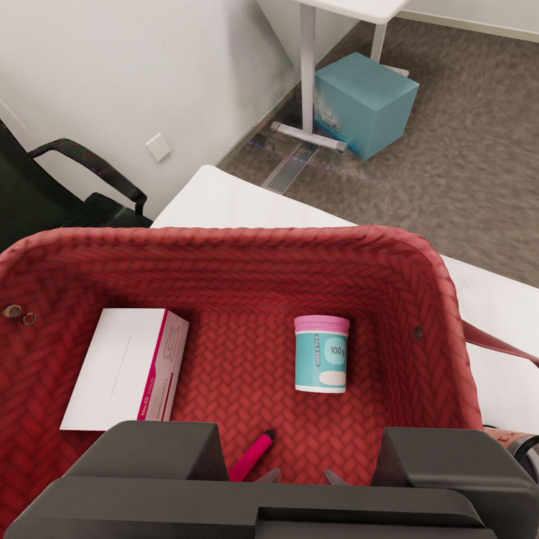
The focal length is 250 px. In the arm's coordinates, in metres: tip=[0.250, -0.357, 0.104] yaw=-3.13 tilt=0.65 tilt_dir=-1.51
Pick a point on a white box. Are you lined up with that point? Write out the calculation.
White box: at (138, 388)
Spot straight below the gripper: (308, 432)
Gap right in the picture ≈ -0.174 m
Gap up in the picture ≈ 0.039 m
Picture right, in the arm's axes = (cos(yaw), sin(yaw)) = (cos(-3.13), sin(-3.13)) = (-1.000, -0.012)
Picture up, in the arm's axes = (-sin(yaw), cos(yaw)) = (0.012, -1.000)
Move = gap right · picture right + gap up · picture up = -0.174 · (-1.000, -0.012) + 0.039 · (0.012, -1.000) = (0.174, -0.037) m
Goal = tip + move = (0.250, -0.357) + (0.174, -0.037) = (0.424, -0.394) m
Distance to move = √(0.174² + (-0.037)²) = 0.178 m
Lined up (within 0.02 m)? 0.178 ≥ 0.02, so no
